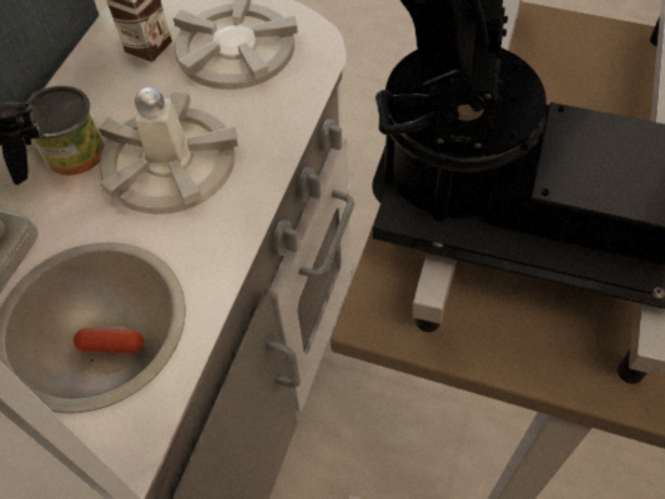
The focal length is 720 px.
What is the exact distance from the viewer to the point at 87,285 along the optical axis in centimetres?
67.6

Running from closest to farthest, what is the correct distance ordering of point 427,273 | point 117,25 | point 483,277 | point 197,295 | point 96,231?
point 427,273 < point 483,277 < point 197,295 < point 96,231 < point 117,25

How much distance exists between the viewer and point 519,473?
24.23 inches

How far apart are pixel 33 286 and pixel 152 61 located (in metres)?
0.289

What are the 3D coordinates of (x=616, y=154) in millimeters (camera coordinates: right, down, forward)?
(184, -62, 461)

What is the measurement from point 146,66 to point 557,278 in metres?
0.527

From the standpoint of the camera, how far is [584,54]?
0.651 meters

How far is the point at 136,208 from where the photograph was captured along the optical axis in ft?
2.227

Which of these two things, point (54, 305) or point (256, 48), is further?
point (256, 48)

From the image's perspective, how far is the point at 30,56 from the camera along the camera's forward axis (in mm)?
745

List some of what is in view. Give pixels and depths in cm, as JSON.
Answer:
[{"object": "oven knob", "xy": [288, 243], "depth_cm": 72.3}, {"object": "tin can", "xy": [76, 126], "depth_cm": 66.4}, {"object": "cupboard door", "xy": [238, 457], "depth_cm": 75.2}, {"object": "toy sausage", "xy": [115, 342], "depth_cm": 64.6}, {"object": "silver-capped container", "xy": [151, 120], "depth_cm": 65.2}]

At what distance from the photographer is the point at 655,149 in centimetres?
46.2

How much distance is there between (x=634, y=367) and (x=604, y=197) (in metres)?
0.108

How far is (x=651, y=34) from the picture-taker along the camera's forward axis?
653mm

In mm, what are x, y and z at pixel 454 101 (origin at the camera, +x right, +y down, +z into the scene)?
(66, -79, 385)

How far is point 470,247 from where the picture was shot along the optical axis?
468 mm

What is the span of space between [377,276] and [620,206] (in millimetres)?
177
